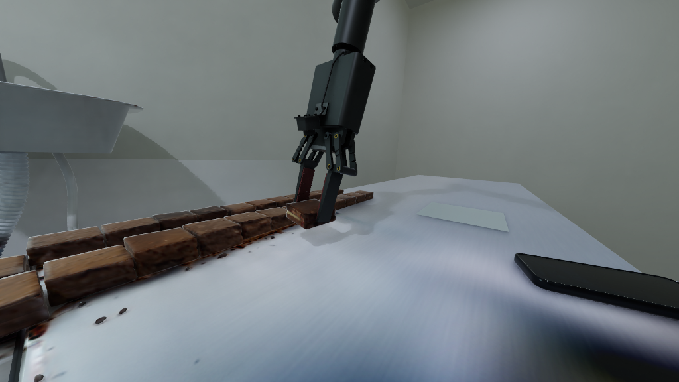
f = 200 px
Identify whichever of the flat rectangular sheet at (465, 217) and the black phone at (596, 280) lies farther from the camera. Reply in plain English.
Answer:
It would be the flat rectangular sheet.
So how far away from us is pixel (8, 8) in this picture? (in centimeters) Roughly is fine. Reply in plain English.
Answer:
54 centimeters, roughly.
Give the depth of pixel (0, 24) relative to the camera. (in centimeters) Roughly is fine. Reply in plain English.
Answer:
Close to 54 centimeters.
